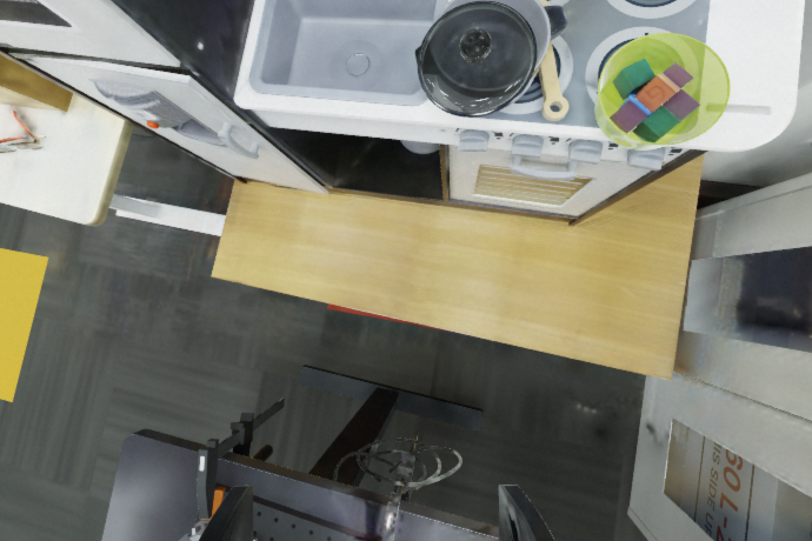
What's the actual width across the black lid at pixel (468, 78)?
Answer: 12.0 cm
Tell me the distance from the camera to the black lid at pixel (468, 78).
Answer: 37.5 cm
Give the depth of the purple block at pixel (678, 102) relative to the camera.
Answer: 38.2 cm
